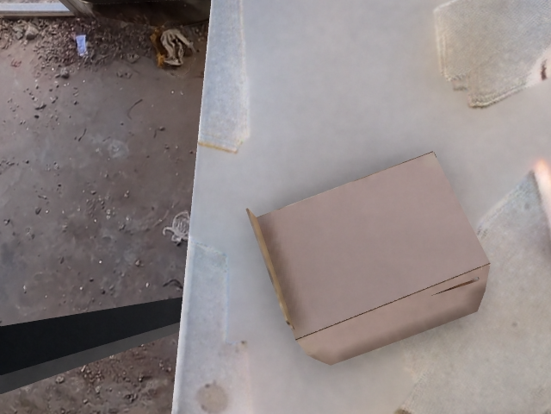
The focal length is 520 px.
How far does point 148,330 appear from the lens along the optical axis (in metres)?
0.672

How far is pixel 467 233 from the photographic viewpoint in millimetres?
228

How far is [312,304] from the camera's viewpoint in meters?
0.237

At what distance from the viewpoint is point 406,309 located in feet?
0.772

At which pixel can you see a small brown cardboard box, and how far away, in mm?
(412, 228), 234 mm

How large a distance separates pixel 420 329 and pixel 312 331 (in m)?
0.052

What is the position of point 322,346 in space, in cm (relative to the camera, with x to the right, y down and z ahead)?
(2.2, 6.5, 24.1)

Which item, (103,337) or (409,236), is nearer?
(409,236)

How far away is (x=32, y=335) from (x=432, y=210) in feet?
1.259

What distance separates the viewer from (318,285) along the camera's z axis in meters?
0.238

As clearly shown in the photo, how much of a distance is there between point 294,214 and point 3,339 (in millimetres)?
312

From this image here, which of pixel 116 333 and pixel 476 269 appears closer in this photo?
pixel 476 269

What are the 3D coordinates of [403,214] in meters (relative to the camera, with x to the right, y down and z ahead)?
(0.058, 0.003, 0.237)

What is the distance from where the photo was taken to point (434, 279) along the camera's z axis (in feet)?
0.744

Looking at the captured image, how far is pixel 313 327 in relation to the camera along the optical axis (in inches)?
9.25

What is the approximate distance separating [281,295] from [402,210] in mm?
67

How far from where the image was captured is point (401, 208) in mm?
238
